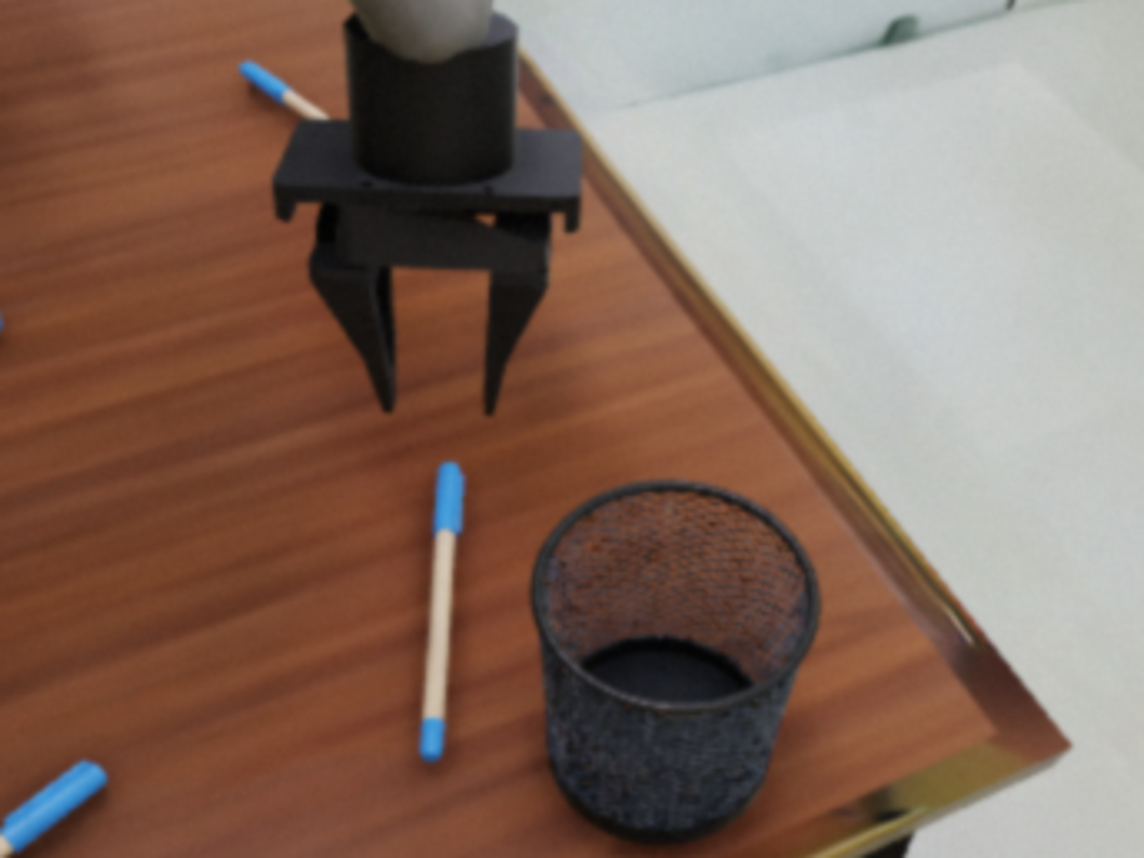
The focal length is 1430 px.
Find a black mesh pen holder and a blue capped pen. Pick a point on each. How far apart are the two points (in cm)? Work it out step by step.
Black mesh pen holder: pixel (646, 686), depth: about 54.4 cm
Blue capped pen: pixel (437, 656), depth: about 54.0 cm
Gap in the image plane: about 8.0 cm
Depth gap = 54.4 - 54.0 = 0.4 cm
Distance = sqrt(gap in the image plane^2 + depth gap^2) = sqrt(8.0^2 + 0.4^2) = 8.0 cm
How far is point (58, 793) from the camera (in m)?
0.493
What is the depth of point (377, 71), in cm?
45.8
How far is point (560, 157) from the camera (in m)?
0.505
